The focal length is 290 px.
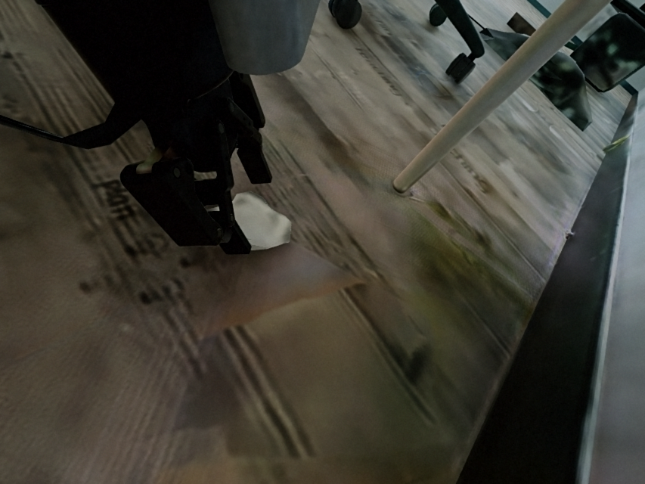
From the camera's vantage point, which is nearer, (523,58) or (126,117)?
(126,117)

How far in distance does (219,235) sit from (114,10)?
0.112 metres

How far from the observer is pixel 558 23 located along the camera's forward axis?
0.240 metres

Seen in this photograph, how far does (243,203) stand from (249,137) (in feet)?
0.187

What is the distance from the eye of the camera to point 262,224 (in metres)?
0.259

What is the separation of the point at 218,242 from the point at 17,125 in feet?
0.416

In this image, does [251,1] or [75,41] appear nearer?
[251,1]

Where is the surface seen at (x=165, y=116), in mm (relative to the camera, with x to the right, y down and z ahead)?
(-81, -65, 147)

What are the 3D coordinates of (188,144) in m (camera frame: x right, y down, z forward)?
(-0.074, -0.055, 0.159)

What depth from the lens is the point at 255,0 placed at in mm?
81

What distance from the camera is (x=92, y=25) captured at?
116 mm

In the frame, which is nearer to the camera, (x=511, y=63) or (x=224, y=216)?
(x=224, y=216)

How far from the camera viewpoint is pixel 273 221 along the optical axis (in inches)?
10.38

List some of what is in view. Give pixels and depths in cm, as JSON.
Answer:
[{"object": "black office chair", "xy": [477, 48], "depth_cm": 73.5}, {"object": "wooden chair", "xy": [576, 15], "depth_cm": 23.2}]

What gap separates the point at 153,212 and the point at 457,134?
31.4cm

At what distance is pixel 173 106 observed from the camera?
0.475ft

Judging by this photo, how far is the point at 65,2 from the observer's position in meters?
0.111

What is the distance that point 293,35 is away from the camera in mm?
94
